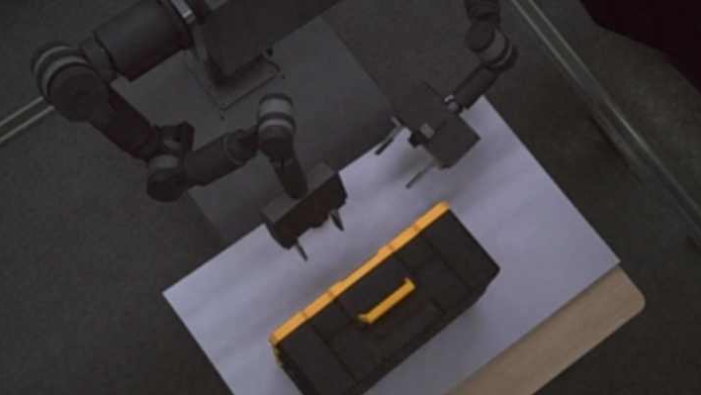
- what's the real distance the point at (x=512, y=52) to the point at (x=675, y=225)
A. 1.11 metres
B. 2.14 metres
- A
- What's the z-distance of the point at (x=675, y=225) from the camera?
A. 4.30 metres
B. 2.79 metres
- B
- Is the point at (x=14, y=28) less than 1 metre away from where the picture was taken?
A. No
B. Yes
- A
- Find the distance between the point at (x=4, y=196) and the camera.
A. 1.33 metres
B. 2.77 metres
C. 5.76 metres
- B
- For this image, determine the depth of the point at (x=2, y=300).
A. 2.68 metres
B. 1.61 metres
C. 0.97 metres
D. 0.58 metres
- A
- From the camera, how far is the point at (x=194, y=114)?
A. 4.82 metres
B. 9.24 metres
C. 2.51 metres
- C
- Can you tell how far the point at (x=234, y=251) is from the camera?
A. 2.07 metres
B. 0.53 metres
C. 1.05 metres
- A
